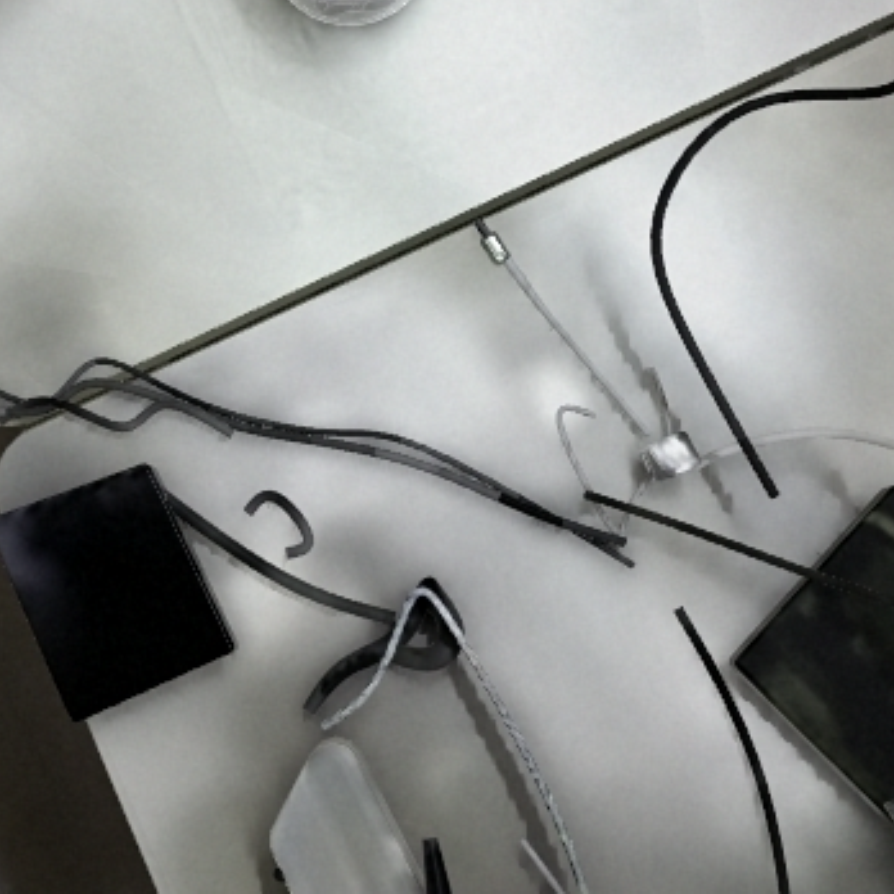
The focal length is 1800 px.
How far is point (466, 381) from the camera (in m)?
1.01
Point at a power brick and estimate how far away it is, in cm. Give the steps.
Position in the image: (98, 617)
Opposite edges: (70, 488), (156, 686)
Span in pixels = √((156 - 70)² + (686 - 488)²) = 216 px
Real span ≈ 11.7 cm
Depth = focal length × real span / span in pixels = 1800 × 11.7 / 216 = 97.5 cm
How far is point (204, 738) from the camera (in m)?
0.99
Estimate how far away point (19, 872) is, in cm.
169.4
